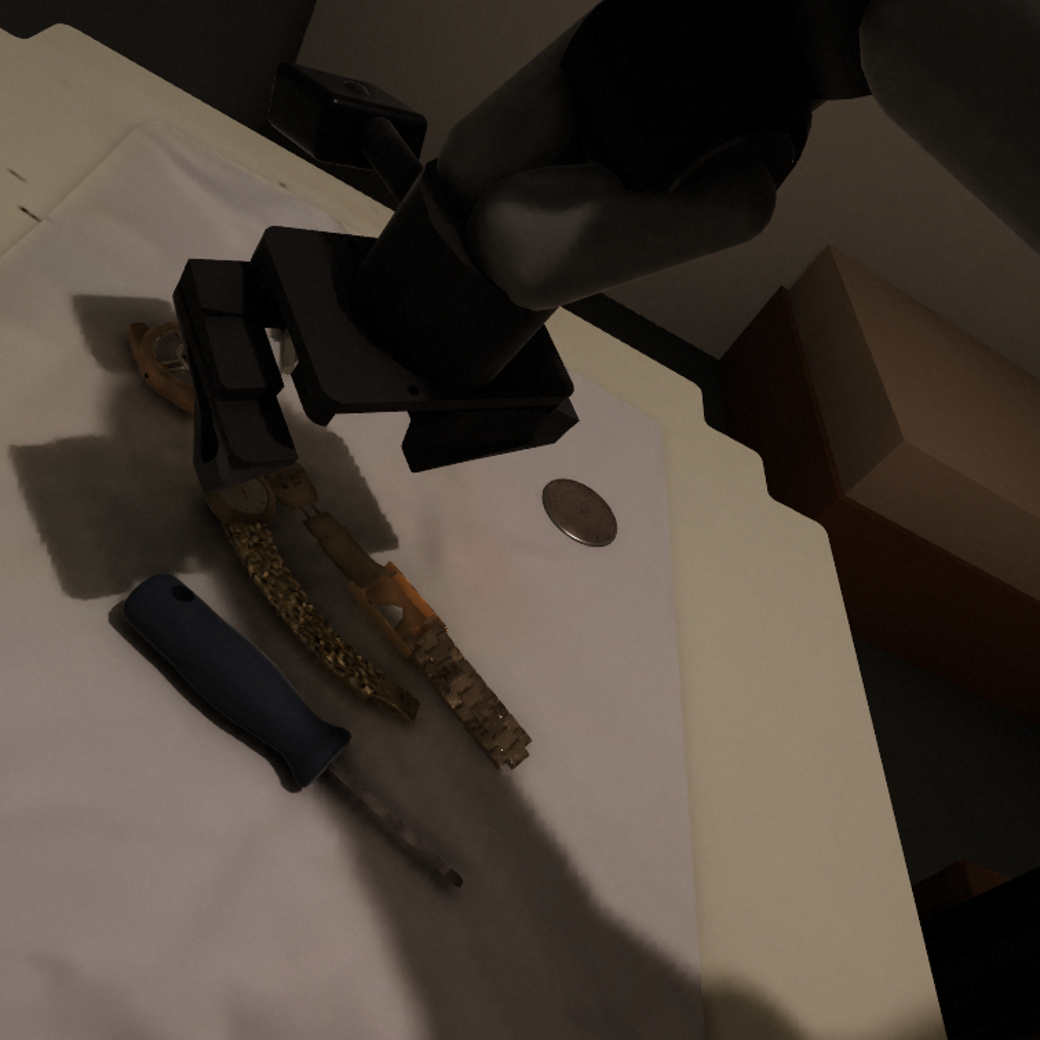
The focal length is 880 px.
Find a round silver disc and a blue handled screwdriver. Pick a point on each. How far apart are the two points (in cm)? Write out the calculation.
Round silver disc: pixel (572, 496), depth ≈ 53.0 cm
Blue handled screwdriver: pixel (287, 726), depth ≈ 31.9 cm
Difference across the image ≈ 13.6 cm
Depth difference = 53.0 - 31.9 = 21.1 cm
Total distance = sqrt(difference across the image^2 + depth difference^2) = sqrt(13.6^2 + 21.1^2) = 25.1 cm
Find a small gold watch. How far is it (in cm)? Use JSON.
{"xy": [240, 524], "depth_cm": 38.1}
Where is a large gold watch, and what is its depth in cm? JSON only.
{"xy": [473, 692], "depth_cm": 39.2}
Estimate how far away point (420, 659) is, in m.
0.389
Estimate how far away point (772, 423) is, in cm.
217.4
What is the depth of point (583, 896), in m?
0.358
